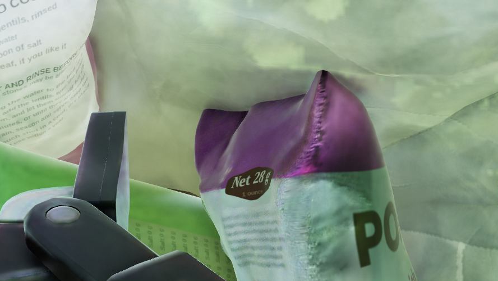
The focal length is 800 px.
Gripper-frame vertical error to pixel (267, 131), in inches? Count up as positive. -0.8
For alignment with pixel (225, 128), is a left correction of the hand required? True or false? True
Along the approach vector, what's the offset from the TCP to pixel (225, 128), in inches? 2.9
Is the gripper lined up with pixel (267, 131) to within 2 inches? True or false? True
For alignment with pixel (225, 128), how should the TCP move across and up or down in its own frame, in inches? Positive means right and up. (-0.5, -1.3)
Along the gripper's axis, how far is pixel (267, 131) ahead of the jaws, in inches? 1.9
